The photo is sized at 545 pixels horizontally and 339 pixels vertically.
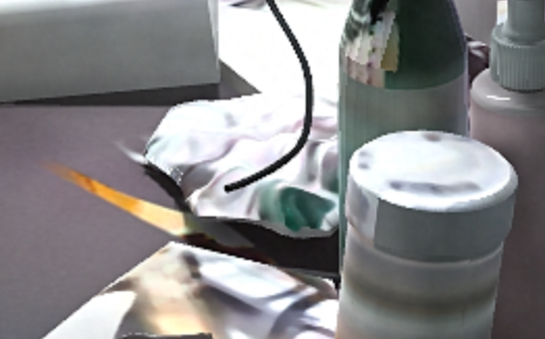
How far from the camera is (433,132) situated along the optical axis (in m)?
1.503

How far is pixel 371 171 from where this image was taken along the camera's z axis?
146.9 centimetres

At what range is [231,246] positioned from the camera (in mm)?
1627

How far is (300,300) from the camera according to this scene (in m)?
1.570

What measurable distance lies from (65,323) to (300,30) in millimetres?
286

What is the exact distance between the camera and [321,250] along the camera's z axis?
1623 mm

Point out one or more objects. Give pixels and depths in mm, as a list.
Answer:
- white tissue pack (127, 17): 1722 mm

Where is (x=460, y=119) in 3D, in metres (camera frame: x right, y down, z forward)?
(0.075, -0.020, 1.549)

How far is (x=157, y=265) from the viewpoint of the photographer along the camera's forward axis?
159.0cm

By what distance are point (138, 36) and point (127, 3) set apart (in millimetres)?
17

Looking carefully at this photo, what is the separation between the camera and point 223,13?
1.802 m

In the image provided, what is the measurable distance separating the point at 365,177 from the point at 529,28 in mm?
89

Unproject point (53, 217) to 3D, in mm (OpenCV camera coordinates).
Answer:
(-93, 20, 1650)

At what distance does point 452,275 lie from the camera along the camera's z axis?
57.74 inches
